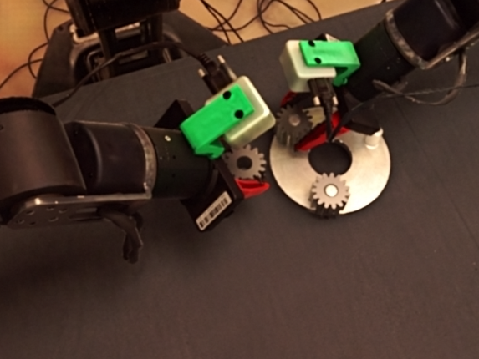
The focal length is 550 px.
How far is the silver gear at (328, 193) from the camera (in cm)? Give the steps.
Real size ≈ 4.4 cm
Opposite edges: (320, 211), (339, 174)
Size in pixels = √((339 - 320)² + (211 - 174)²) = 42 px
Depth = focal length × real size / size in pixels = 550 × 4.4 / 42 = 57.6 cm
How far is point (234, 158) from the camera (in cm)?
52.6
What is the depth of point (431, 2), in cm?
47.0
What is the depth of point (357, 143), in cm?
63.0
